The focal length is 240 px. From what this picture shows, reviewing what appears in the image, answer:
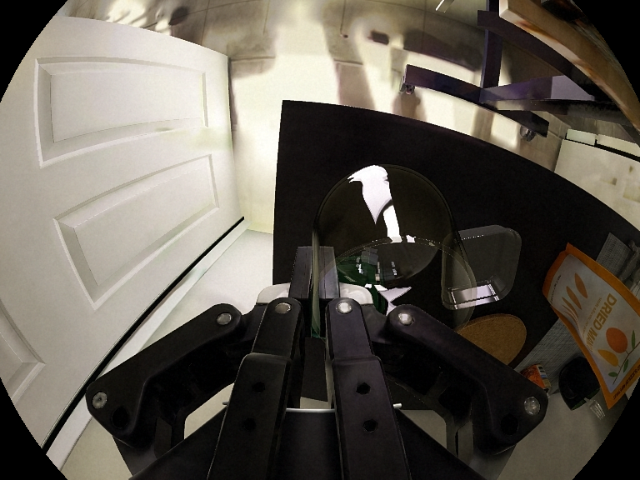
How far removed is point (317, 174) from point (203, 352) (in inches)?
7.24

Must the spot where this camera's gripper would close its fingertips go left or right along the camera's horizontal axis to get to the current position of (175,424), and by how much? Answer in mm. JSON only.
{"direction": "left", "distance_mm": 42}

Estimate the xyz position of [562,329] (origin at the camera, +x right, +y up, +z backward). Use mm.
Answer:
(432, -159, -247)

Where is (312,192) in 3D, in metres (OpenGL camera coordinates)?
(-0.007, 0.044, -0.223)

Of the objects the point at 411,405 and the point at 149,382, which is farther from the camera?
the point at 411,405

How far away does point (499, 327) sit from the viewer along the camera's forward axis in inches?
9.85

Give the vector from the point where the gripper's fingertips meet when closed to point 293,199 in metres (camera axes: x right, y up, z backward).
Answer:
(-0.023, 0.051, -0.112)

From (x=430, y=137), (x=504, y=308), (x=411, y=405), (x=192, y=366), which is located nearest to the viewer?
(x=192, y=366)

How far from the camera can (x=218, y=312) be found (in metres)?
0.068

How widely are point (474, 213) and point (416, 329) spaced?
19.6cm

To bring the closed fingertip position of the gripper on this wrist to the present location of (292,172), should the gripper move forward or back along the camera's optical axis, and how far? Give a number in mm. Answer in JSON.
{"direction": "forward", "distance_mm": 100}

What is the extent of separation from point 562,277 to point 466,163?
196 millimetres

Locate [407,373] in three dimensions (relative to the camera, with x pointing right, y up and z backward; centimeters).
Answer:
(3.0, -4.7, -7.1)

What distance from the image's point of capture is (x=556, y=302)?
7.52 inches

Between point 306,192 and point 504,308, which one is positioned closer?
point 306,192

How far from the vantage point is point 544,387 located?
24.1cm

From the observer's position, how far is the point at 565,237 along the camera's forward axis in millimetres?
187

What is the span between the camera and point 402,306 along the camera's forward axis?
0.071m

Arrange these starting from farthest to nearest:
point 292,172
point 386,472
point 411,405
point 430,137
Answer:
point 411,405
point 292,172
point 430,137
point 386,472

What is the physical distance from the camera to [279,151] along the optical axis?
0.209m

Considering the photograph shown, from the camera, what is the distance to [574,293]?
156 mm

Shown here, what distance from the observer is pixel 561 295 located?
0.178 metres

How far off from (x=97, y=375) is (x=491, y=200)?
76.8 centimetres

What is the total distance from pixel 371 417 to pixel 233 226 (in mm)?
1047

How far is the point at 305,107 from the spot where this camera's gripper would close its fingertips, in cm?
14.6

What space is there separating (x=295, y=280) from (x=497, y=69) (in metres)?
0.996

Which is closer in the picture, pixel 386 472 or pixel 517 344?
pixel 386 472
